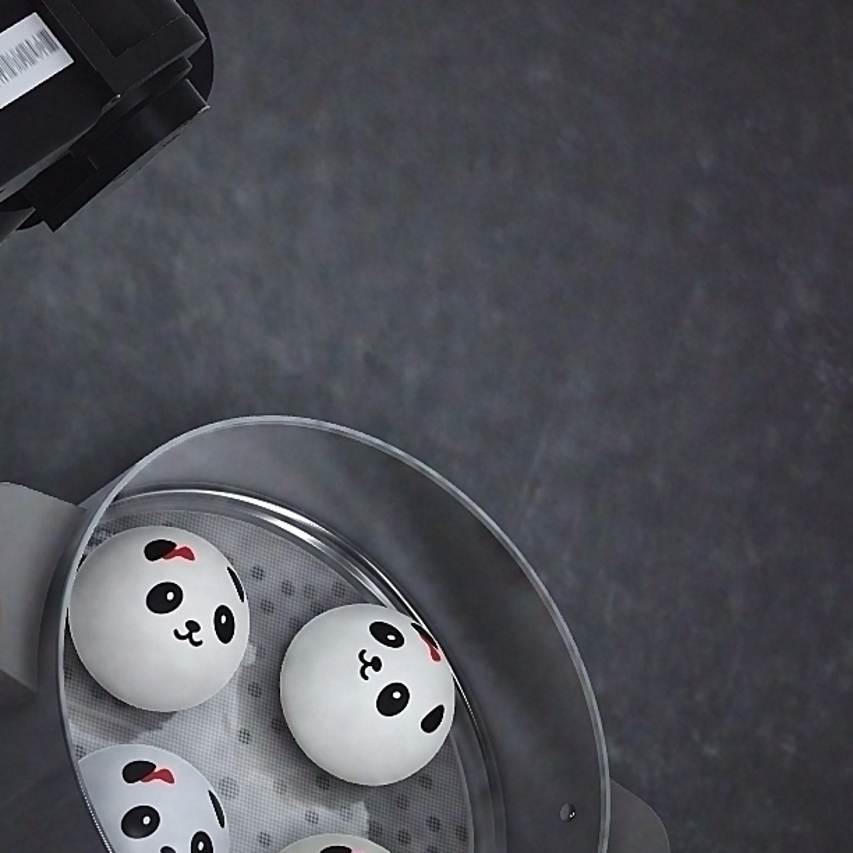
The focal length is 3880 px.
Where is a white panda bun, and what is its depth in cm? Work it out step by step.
Location: (137, 615)
Edge pixels: (117, 533), (201, 702)
Apparent size = √((201 - 117)² + (702 - 533)²) = 189 px
Physical size ≈ 6.9 cm
Distance from the camera = focal length × physical size / apparent size = 3880 × 6.9 / 189 = 141.7 cm
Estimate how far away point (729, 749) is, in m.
1.60
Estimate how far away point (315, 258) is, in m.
1.58
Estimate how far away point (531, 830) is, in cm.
148.3
